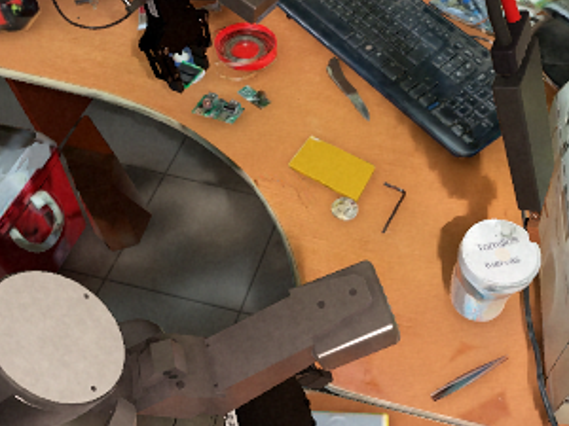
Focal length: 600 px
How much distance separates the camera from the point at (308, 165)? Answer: 75.3 centimetres
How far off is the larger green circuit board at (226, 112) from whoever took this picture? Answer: 80.8 centimetres
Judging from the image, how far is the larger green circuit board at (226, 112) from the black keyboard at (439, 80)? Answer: 28.7 centimetres
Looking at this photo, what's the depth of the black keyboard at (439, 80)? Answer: 80.2 centimetres
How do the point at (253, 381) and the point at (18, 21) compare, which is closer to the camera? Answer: The point at (253, 381)
